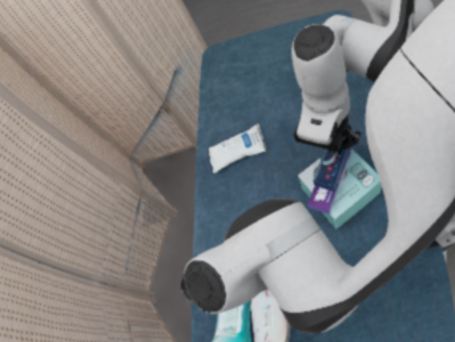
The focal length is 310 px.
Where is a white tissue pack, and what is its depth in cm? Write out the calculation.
Location: (221, 159)
Opposite edges: (210, 159), (262, 137)
Apparent span = √((262 - 210)² + (159 - 137)²) = 56 px
True span ≈ 19.2 cm
Distance from the camera = focal length · true span / apparent span = 310 · 19.2 / 56 = 106.3 cm
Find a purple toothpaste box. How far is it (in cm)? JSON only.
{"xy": [321, 194], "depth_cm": 72.8}
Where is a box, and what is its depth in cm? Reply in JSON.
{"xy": [361, 193], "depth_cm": 72.9}
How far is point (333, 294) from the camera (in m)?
0.286
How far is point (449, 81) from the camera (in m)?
0.175
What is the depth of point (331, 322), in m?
0.287
